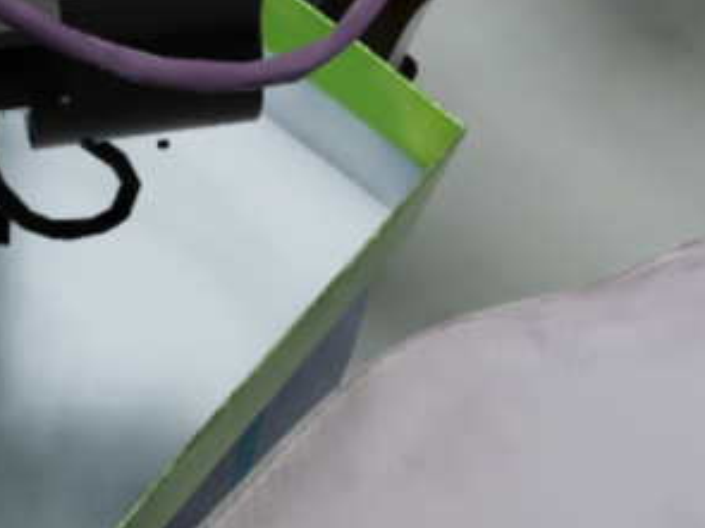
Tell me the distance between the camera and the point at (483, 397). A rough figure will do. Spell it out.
twenty-six inches
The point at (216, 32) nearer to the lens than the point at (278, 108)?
yes
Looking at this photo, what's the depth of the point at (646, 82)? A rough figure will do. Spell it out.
fifty-three inches
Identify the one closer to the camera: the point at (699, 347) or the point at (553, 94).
the point at (699, 347)
